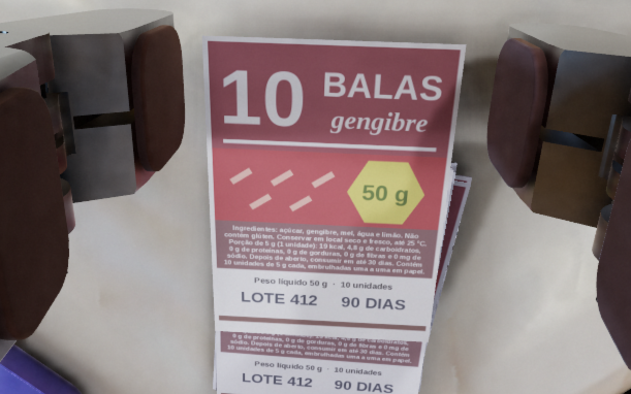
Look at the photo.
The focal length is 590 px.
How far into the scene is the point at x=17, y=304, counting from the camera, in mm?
About 70 mm from the camera.
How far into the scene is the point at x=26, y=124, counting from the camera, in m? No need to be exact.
Estimated at 0.07 m.
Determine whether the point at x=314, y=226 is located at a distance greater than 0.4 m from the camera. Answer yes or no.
no
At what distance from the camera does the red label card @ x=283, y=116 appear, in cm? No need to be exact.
Roughly 16 cm from the viewpoint.
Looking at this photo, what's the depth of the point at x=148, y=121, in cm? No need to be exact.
Looks like 12 cm.
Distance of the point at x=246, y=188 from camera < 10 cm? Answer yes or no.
no
